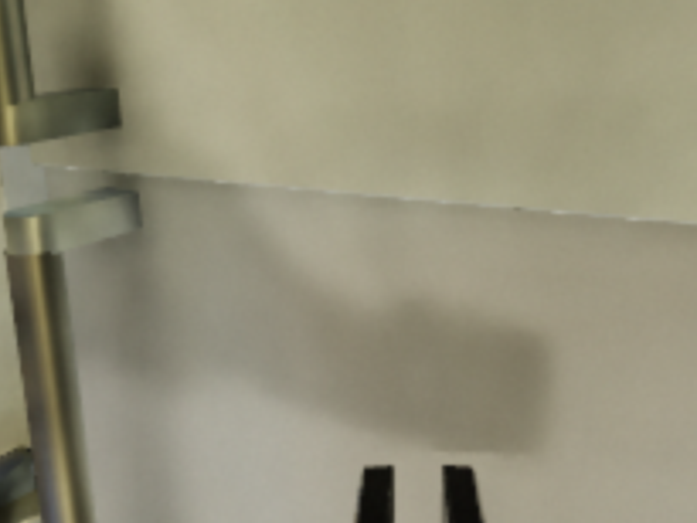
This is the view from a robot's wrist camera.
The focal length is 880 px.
[request] Depth to the spot at pixel (589, 273), please. (Unit: centimetres) Tell me briefly.
[reply] The depth is 17.9 centimetres.
[request] Depth to the spot at pixel (450, 283), please. (Unit: centimetres) Tell me briefly.
[reply] The depth is 20.1 centimetres.
[request] Depth to the spot at pixel (498, 521), please. (Unit: centimetres) Tell me briefly.
[reply] The depth is 21.0 centimetres.
[request] Depth to the spot at pixel (610, 419), please. (Unit: centimetres) Tell me briefly.
[reply] The depth is 18.6 centimetres.
